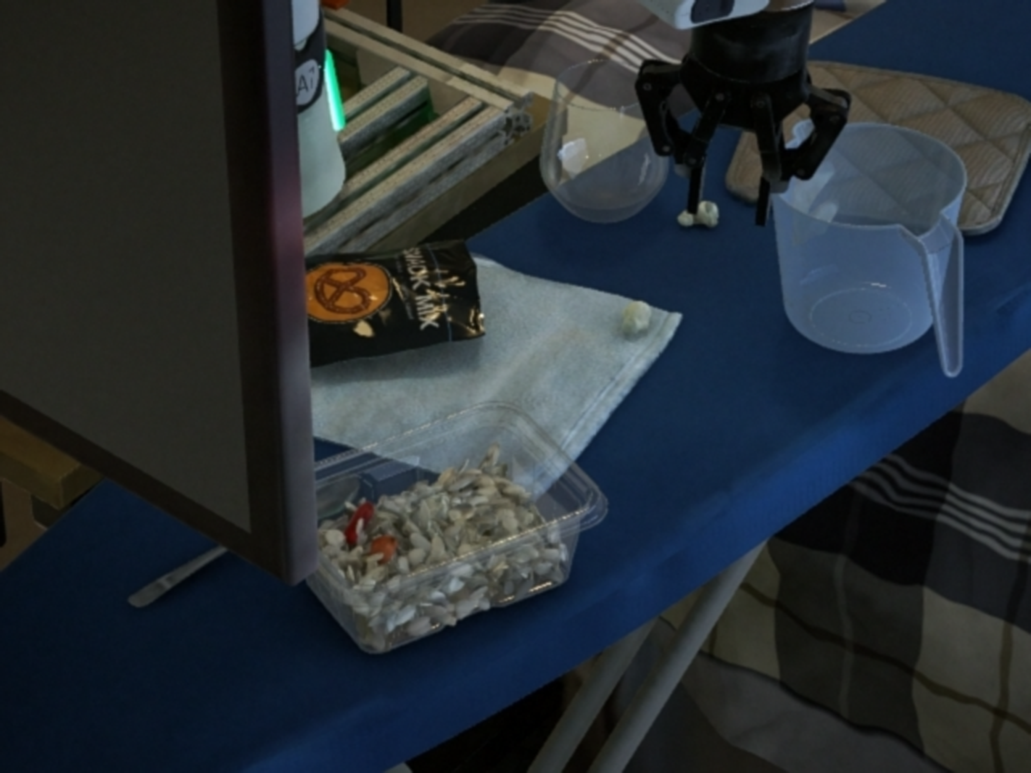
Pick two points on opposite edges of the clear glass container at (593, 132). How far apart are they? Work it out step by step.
Real size ≈ 11.7 cm
Opposite edges: (572, 66), (622, 220)
Size in pixels = √((622 - 572)² + (220 - 66)²) = 162 px
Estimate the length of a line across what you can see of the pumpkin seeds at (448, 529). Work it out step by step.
Real size ≈ 3.4 cm
Opposite edges: (422, 525), (476, 534)
Size in pixels = √((476 - 422)² + (534 - 525)²) = 55 px
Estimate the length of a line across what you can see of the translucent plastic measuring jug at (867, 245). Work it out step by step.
Real size ≈ 16.4 cm
Opposite edges: (865, 352), (870, 122)
Size in pixels = √((870 - 865)² + (352 - 122)²) = 230 px
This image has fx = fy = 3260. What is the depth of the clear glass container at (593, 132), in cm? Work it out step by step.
Distance = focal length · real size / size in pixels = 3260 · 11.7 / 162 = 235.4 cm
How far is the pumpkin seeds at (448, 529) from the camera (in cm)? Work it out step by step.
Distance = focal length · real size / size in pixels = 3260 · 3.4 / 55 = 201.5 cm
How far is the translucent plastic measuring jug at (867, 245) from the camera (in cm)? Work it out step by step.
Distance = focal length · real size / size in pixels = 3260 · 16.4 / 230 = 232.5 cm
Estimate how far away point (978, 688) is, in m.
2.615
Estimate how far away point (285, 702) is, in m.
1.958
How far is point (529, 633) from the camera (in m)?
2.013
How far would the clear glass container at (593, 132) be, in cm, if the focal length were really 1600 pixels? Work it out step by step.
Distance = focal length · real size / size in pixels = 1600 · 11.7 / 162 = 115.6 cm
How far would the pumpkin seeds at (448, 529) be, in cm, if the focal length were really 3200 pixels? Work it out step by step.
Distance = focal length · real size / size in pixels = 3200 · 3.4 / 55 = 197.8 cm
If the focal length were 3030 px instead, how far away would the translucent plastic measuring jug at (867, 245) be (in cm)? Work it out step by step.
Distance = focal length · real size / size in pixels = 3030 · 16.4 / 230 = 216.1 cm
